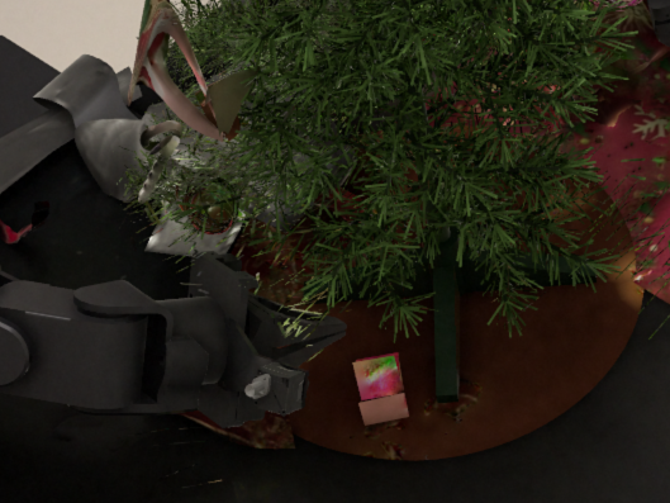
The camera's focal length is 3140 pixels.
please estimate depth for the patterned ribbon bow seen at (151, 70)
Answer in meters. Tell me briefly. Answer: 1.92 m from the camera.
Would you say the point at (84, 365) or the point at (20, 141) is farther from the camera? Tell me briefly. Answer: Farther: the point at (20, 141)
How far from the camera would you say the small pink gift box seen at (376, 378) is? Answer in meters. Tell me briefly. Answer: Around 2.06 m.
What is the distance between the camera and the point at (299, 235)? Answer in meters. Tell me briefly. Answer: 2.19 m.
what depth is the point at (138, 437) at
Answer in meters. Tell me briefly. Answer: Estimated at 2.10 m.
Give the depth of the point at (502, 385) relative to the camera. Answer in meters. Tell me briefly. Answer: About 2.08 m from the camera.
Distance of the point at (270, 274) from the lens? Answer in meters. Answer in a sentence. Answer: It's about 2.18 m away.
